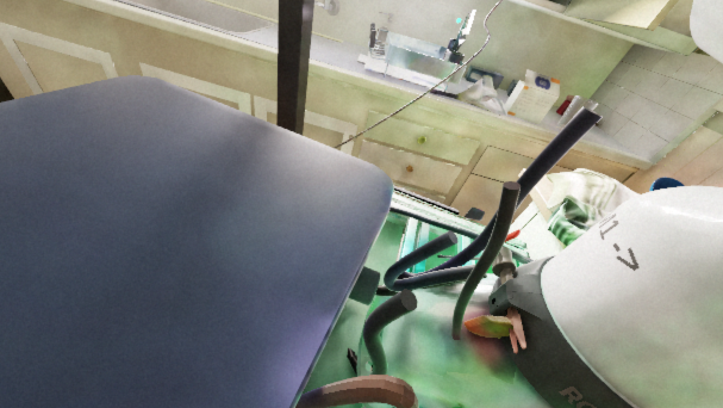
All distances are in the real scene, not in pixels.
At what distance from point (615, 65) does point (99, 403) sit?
1891 mm

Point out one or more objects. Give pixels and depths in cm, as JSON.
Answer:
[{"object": "dish rack", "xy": [397, 51], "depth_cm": 89.7}, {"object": "kitchen drawer", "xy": [447, 173], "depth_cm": 112.2}, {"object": "crumpled whitish wrapper", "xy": [473, 98], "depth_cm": 97.1}]

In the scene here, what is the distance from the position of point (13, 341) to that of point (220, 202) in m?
0.114

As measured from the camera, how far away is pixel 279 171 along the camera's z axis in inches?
9.61

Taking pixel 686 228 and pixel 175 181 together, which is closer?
pixel 686 228

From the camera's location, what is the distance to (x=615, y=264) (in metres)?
0.133

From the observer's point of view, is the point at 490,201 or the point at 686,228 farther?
the point at 490,201

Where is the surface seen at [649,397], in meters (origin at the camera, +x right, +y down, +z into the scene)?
(0.147, 0.098, 0.127)

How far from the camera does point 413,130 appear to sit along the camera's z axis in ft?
3.304

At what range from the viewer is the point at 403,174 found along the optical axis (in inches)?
45.48

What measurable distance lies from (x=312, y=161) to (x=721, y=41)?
282 millimetres

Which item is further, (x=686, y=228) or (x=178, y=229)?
(x=178, y=229)

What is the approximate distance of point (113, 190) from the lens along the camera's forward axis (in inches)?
7.32

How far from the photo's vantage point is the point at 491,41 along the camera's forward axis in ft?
3.939

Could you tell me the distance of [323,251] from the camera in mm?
190

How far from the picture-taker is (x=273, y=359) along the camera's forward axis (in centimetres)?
13.4

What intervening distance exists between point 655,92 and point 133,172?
164.7cm

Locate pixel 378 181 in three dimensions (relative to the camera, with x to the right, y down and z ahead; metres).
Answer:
(0.018, -0.024, 0.270)
